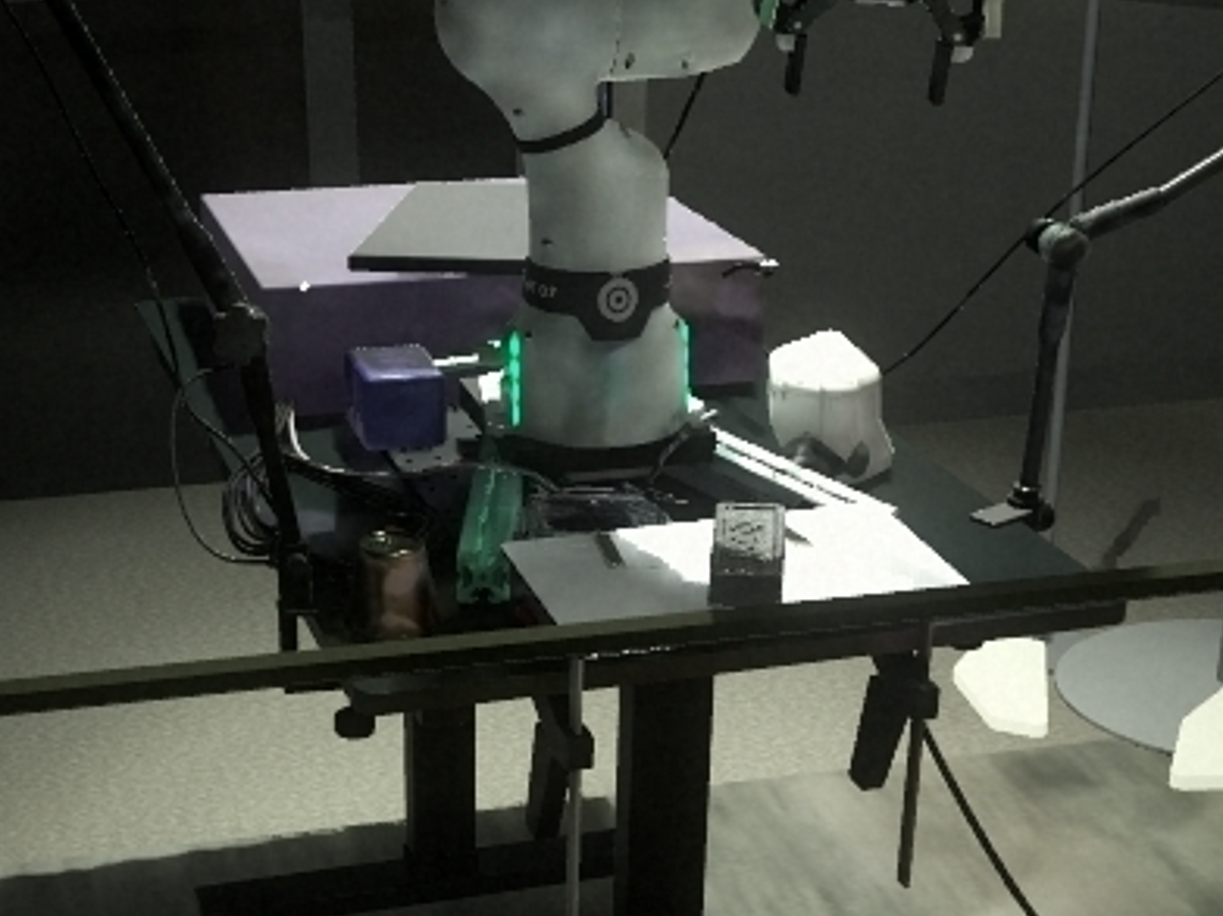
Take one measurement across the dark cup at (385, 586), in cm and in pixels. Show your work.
Actual size ≈ 6.0 cm
Endpoints: (351, 586), (433, 586)
Size in pixels = 433 - 351 = 82 px
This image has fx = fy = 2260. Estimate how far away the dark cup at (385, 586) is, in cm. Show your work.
Distance from the camera = focal length · actual size / size in pixels = 2260 · 6.0 / 82 = 165.4 cm
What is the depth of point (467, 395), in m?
1.958
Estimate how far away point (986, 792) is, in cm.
304.4
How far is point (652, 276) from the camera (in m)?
1.784
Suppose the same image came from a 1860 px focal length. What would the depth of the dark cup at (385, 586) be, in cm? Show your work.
Distance from the camera = focal length · actual size / size in pixels = 1860 · 6.0 / 82 = 136.1 cm
